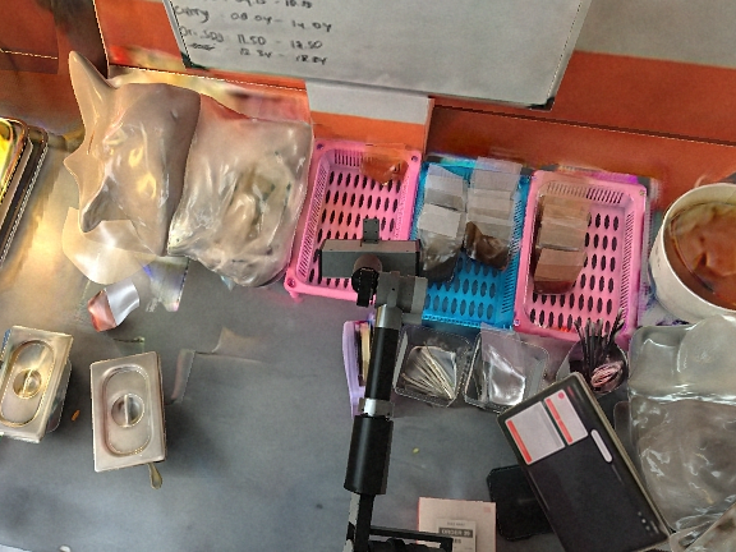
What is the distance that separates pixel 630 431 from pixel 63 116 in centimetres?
120.9

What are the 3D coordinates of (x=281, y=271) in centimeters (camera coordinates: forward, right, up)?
(130.7, -14.8, 0.8)

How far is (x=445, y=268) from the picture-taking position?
136.5 centimetres

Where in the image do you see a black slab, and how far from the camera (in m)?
[583,504], 1.134 m

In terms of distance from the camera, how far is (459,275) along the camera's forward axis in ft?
4.520

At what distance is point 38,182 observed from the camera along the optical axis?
1.474 metres

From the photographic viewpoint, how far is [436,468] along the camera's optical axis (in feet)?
4.154

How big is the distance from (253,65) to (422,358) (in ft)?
1.813

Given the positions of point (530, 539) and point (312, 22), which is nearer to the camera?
point (312, 22)

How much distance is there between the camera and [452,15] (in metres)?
1.053

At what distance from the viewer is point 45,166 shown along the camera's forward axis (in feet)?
4.873

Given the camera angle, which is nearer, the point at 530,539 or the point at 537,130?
the point at 530,539

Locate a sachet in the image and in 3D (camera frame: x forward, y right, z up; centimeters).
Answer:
(495, 184), at (137.9, 22.6, 16.3)

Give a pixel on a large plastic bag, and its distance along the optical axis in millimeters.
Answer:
(242, 171), 1303 millimeters

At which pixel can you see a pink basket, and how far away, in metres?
[291, 284], 1.322 metres

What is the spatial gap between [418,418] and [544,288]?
31.3 centimetres

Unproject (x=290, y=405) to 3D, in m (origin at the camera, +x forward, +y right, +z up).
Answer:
(1.308, -0.133, -0.223)

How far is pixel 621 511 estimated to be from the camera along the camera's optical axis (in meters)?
1.094

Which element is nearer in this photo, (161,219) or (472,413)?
(161,219)

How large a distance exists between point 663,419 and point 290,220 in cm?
66.0

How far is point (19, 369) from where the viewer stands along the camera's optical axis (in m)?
1.245
